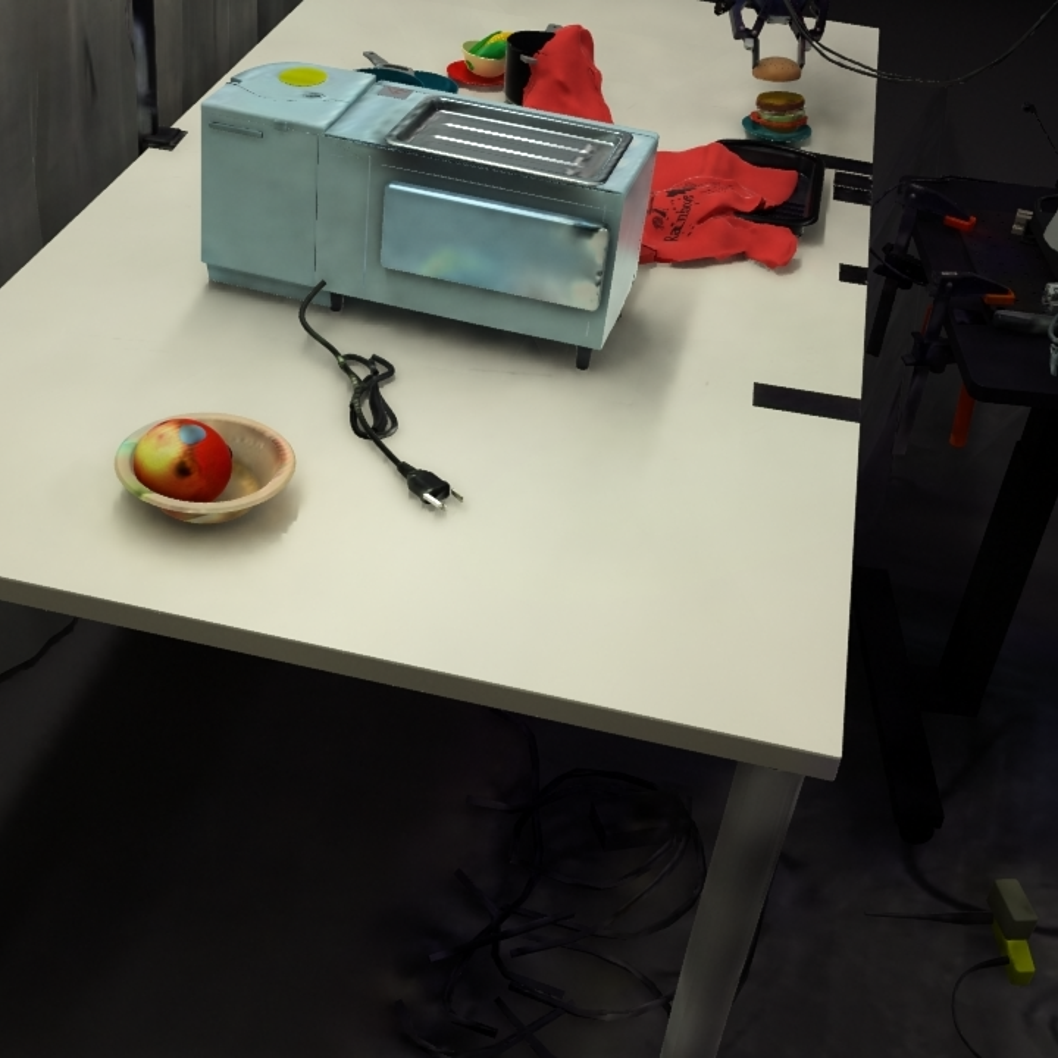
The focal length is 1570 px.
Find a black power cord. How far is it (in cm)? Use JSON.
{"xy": [420, 482], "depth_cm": 142.7}
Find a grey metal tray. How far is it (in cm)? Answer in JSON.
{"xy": [498, 143], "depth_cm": 161.1}
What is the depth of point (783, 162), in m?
2.11
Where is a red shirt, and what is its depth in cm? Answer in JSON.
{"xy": [682, 209], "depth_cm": 191.9}
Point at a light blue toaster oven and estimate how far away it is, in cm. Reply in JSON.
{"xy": [510, 241], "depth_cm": 156.4}
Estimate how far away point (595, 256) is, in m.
1.55
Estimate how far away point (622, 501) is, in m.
1.46
